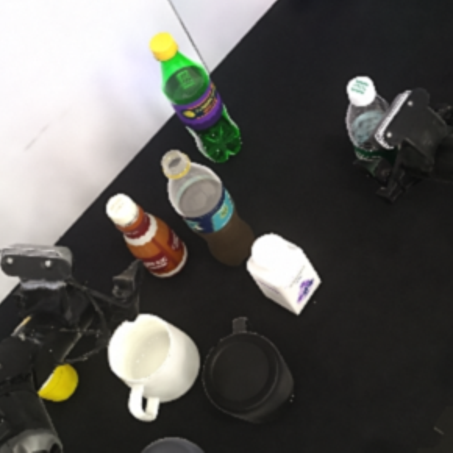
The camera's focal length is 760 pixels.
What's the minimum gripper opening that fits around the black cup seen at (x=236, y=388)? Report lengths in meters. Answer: 0.117
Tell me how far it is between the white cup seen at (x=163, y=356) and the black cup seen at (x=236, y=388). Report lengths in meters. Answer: 0.144
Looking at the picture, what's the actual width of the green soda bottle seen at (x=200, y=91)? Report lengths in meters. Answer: 0.061
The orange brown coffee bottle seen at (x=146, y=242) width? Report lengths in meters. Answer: 0.054
